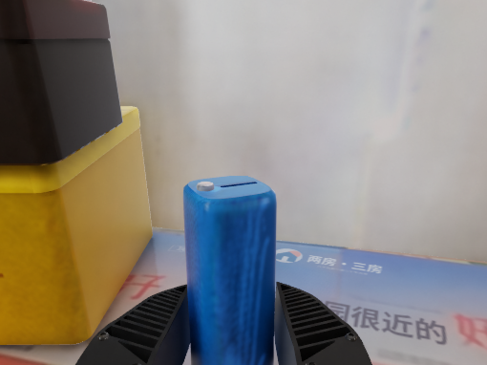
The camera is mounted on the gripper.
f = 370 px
side offset from the gripper to the black box at (11, 92) (millimeters)	99 left
